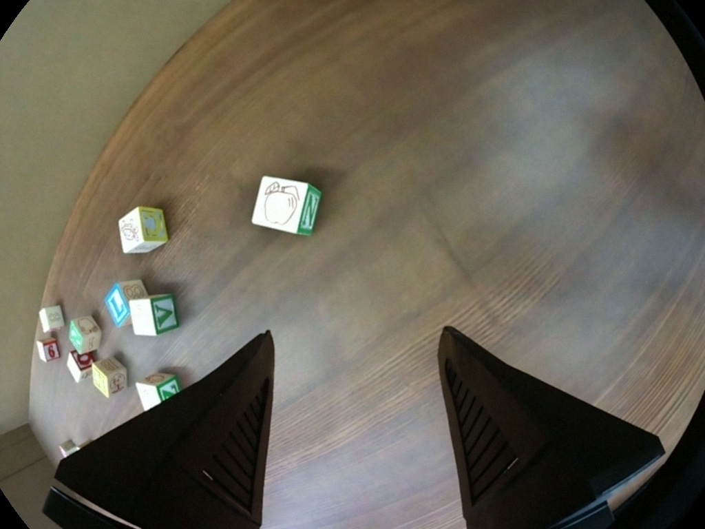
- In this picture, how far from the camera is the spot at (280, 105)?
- 18.8 cm.
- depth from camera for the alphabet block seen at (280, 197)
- 16.0 cm.
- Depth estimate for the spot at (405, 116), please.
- 17.5 cm.
